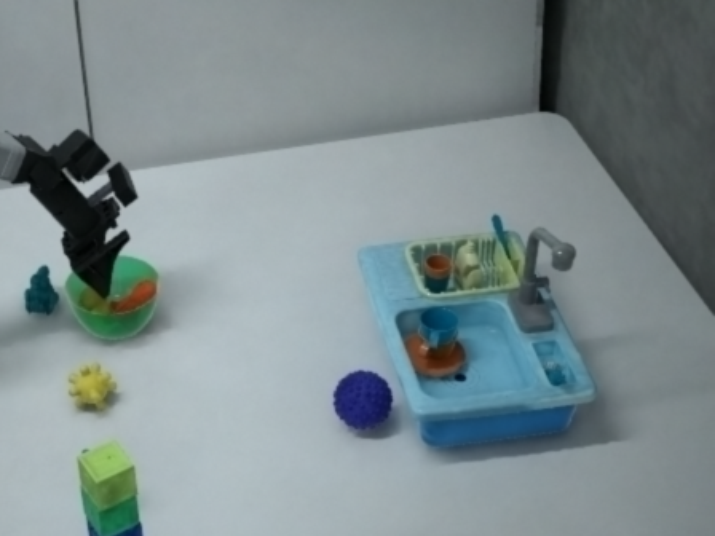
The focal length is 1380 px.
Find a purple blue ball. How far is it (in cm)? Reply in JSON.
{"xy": [351, 396], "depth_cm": 198.2}
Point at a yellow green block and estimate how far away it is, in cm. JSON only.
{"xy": [101, 477], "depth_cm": 168.6}
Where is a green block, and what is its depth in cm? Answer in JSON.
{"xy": [106, 527], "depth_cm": 173.4}
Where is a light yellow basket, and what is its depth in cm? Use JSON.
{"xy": [500, 270], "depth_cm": 216.5}
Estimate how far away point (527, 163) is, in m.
2.552
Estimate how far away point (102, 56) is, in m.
2.441
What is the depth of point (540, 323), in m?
2.025
